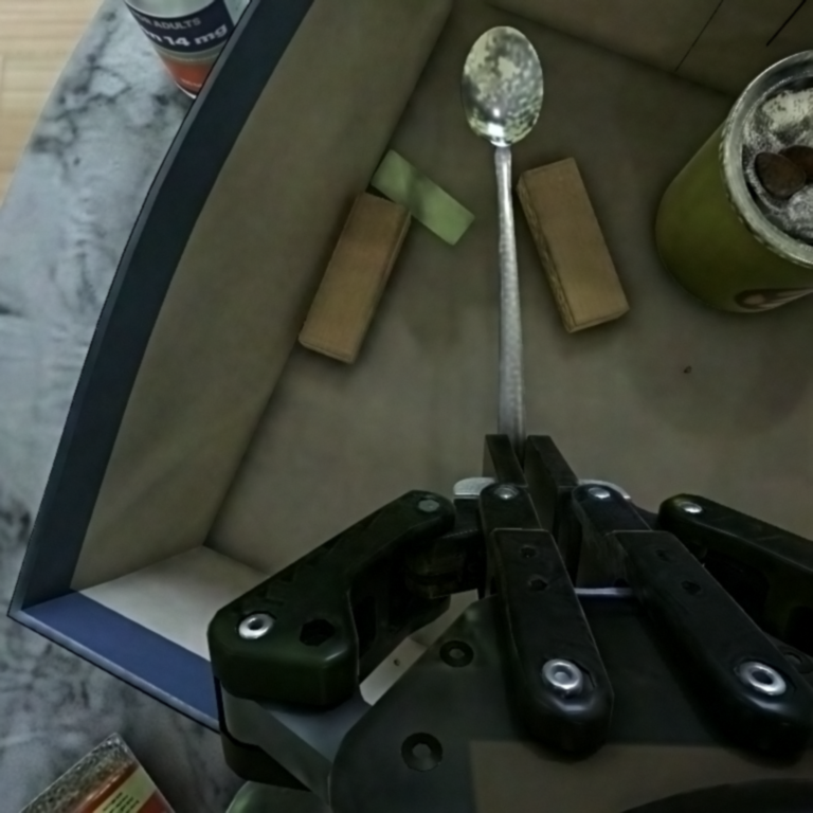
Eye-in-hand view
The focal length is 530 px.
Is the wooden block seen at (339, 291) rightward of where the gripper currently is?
Nope
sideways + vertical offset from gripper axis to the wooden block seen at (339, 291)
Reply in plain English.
To line the gripper up with the wooden block seen at (339, 291) in its own frame, it should move 2.6 inches left and 1.7 inches up.
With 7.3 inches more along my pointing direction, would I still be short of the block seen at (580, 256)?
Nope
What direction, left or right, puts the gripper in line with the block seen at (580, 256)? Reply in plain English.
Hmm, right.
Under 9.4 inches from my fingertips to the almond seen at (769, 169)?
Yep
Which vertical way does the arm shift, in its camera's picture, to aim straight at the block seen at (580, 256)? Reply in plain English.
Shift up, then it points at the block seen at (580, 256).
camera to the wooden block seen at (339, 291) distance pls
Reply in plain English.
Estimated at 9.5 inches.
